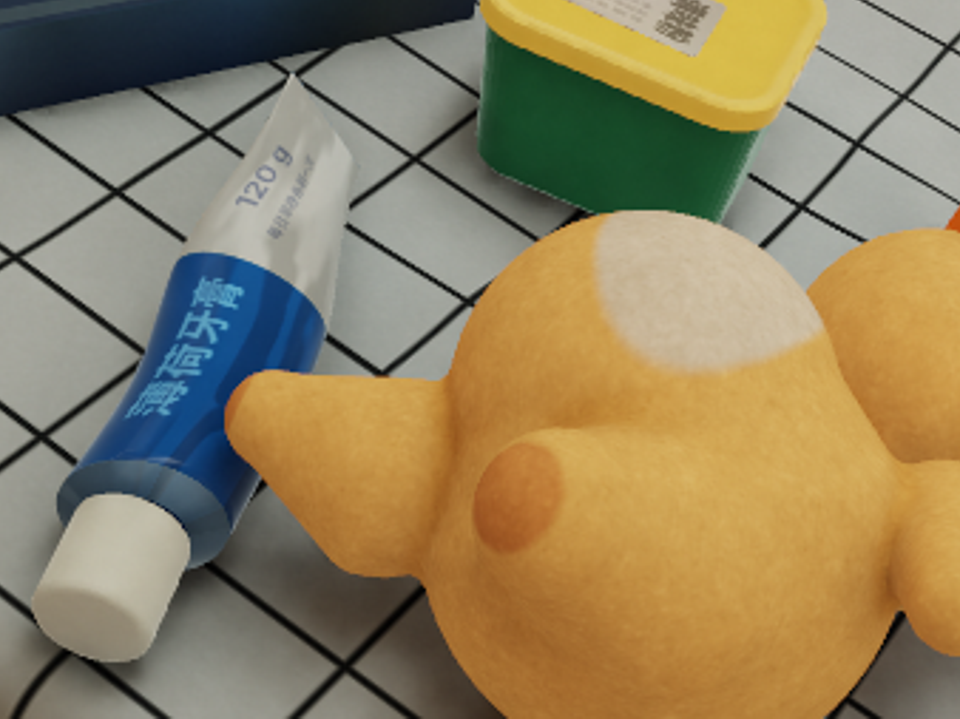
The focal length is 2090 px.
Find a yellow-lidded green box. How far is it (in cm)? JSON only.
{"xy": [629, 152], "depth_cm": 58.7}
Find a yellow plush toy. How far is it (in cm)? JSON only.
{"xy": [722, 535], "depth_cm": 40.3}
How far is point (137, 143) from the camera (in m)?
0.59
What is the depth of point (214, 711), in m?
0.46
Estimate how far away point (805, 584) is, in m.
0.41
